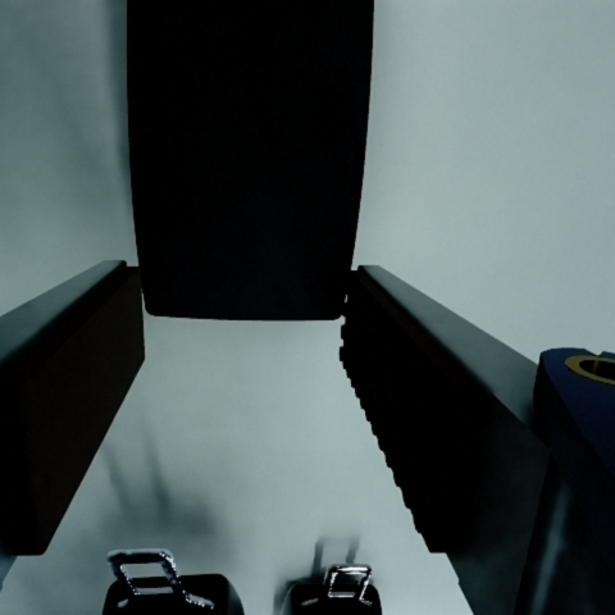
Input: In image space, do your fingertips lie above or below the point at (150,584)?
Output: above
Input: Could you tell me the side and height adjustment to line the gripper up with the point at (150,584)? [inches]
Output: left: 1.5 inches, then down: 4.9 inches
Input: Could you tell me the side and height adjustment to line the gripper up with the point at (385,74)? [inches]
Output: right: 1.4 inches, then up: 2.0 inches
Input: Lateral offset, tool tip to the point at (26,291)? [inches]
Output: left: 2.7 inches
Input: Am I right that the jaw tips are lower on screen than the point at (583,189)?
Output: yes
